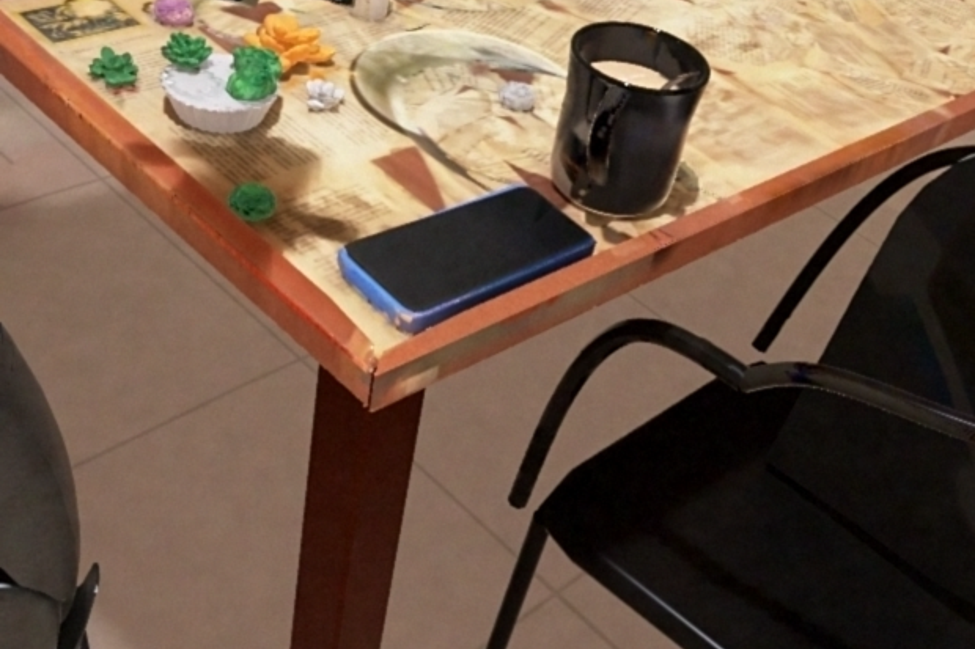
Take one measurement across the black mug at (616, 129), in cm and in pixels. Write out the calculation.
True size ≈ 12.0 cm
Edge pixels: (589, 210), (651, 26)
Size in pixels = √((651 − 589)² + (210 − 26)²) = 194 px
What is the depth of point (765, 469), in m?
1.065
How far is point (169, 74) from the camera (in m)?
0.742
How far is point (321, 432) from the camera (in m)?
0.757
